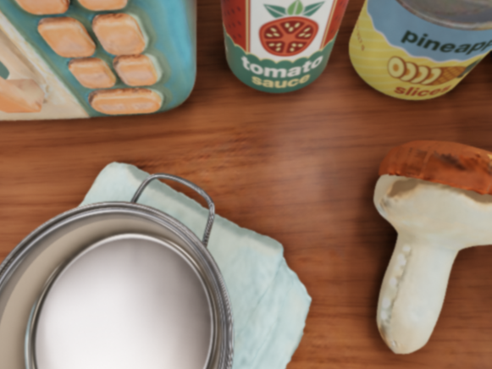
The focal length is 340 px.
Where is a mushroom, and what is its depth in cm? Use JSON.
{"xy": [439, 218], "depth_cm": 12.7}
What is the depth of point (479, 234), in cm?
12.6
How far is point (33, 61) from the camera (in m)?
0.15
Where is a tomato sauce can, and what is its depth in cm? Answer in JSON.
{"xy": [263, 1], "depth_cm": 13.8}
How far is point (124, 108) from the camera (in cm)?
17.8
